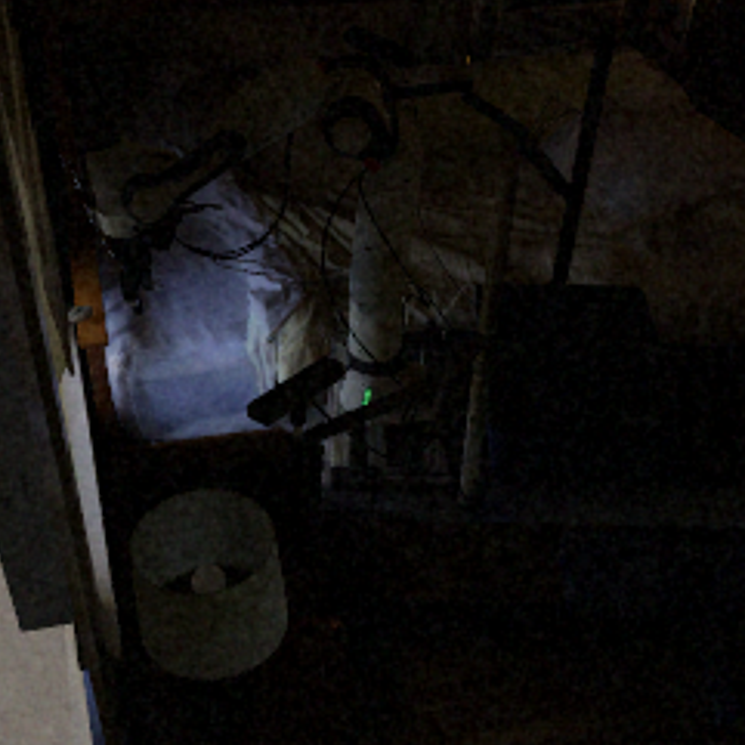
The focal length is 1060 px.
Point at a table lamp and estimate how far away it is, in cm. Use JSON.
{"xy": [208, 647], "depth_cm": 184.3}
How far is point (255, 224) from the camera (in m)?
2.89
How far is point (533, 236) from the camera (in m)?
2.98
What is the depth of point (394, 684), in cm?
285.9
